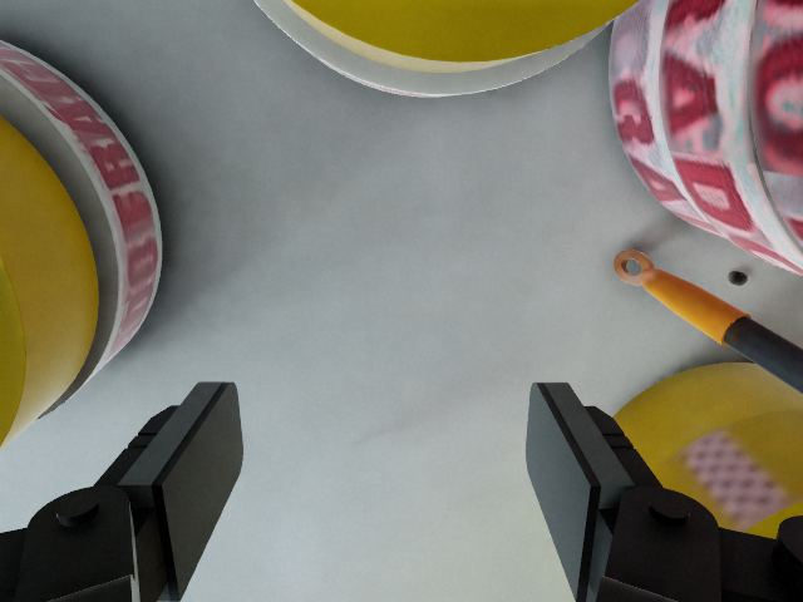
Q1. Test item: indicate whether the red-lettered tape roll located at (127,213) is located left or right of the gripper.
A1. left

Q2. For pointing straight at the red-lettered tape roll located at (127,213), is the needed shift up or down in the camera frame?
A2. up

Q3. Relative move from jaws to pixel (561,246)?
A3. 6.9cm right, 1.2cm up, 11.9cm forward

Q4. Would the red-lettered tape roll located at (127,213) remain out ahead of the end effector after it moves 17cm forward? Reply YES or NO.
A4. NO

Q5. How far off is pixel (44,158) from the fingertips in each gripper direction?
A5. 10.5cm left, 5.0cm up, 7.0cm forward

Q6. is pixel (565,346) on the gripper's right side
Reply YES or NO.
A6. YES

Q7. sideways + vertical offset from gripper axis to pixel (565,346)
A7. 7.5cm right, 3.3cm down

